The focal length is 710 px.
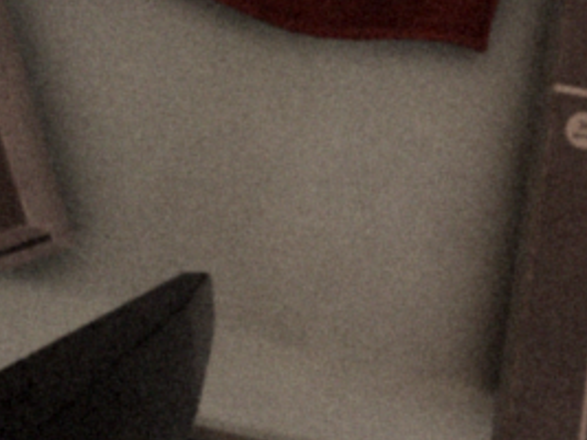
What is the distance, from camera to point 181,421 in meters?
0.098

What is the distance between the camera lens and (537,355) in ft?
0.515

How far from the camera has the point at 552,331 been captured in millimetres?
158

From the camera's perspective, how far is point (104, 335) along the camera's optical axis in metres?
0.086

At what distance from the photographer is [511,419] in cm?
15.5

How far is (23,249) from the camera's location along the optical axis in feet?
0.543

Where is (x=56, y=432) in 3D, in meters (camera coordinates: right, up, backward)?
(-0.021, -0.019, -0.067)

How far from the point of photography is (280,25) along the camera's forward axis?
182 millimetres

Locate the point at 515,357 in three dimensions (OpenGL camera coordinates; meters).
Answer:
(0.051, -0.031, -0.158)

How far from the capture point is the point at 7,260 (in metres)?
0.169

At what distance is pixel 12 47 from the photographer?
7.11 inches

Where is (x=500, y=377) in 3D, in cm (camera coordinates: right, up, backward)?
(5.0, -3.8, -16.8)
